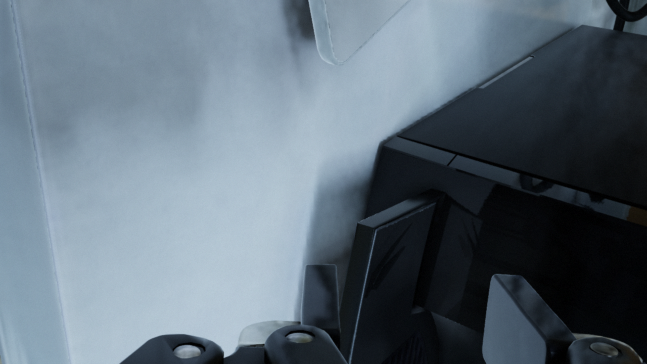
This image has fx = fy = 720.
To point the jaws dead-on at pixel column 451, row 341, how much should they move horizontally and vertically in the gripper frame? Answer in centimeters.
Right: 5.2 cm, down: 10.0 cm

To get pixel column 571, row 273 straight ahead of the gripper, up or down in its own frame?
Down

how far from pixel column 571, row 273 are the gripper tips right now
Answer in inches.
Approximately 6.0 in

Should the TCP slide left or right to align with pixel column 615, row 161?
Right

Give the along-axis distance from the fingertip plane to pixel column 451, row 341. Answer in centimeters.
Approximately 17.9 cm

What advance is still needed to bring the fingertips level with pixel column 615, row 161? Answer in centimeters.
Approximately 16.5 cm

